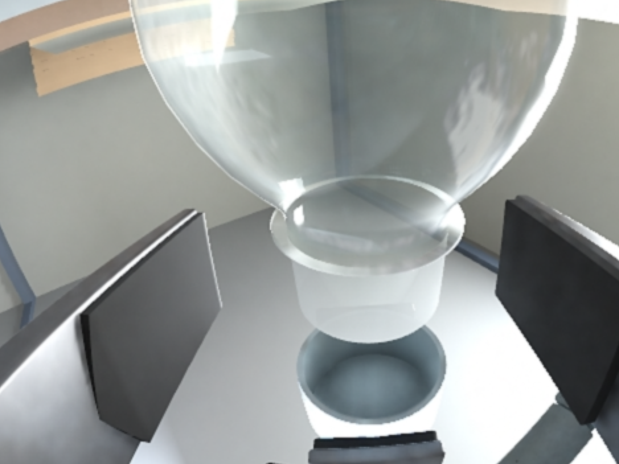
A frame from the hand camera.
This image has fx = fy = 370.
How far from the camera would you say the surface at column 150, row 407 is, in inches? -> 2.3
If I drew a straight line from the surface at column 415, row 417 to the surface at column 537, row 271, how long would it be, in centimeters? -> 4.2
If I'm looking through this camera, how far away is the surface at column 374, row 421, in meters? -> 0.071
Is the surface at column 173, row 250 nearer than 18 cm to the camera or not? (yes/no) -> Yes.
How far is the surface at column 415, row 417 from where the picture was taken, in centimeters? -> 7.2
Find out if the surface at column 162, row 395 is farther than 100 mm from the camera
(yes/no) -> No.
